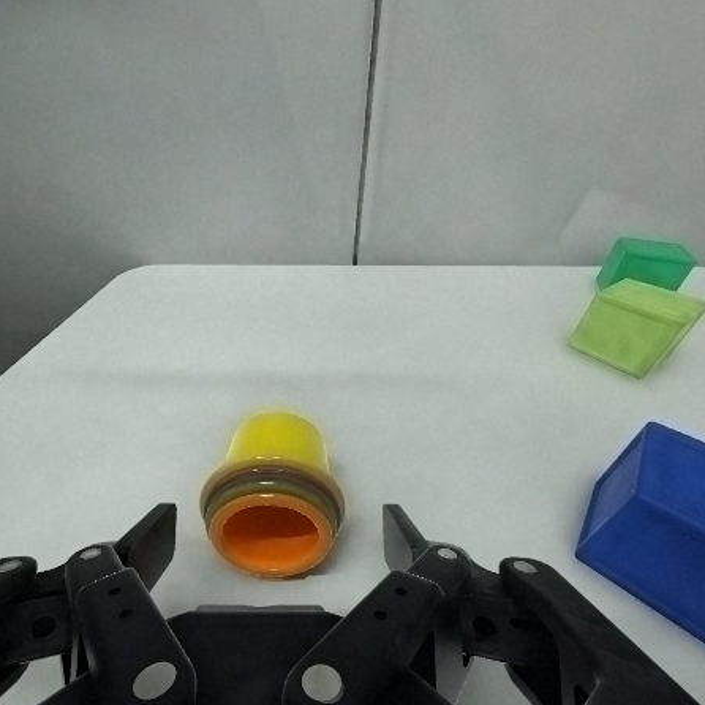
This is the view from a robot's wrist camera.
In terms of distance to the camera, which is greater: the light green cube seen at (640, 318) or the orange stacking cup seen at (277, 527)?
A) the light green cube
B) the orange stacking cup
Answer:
A
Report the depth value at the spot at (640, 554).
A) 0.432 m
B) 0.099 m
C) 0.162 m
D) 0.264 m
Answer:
C
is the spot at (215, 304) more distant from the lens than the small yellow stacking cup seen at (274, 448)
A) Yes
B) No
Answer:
A
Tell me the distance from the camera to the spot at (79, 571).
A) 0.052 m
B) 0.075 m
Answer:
B
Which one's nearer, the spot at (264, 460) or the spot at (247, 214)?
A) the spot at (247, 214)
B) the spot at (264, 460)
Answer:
B
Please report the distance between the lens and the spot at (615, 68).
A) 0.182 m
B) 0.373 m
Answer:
B
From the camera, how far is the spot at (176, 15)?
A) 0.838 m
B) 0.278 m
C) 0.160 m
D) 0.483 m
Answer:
B
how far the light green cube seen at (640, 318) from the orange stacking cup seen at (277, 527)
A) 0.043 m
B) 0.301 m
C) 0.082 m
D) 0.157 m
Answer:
B
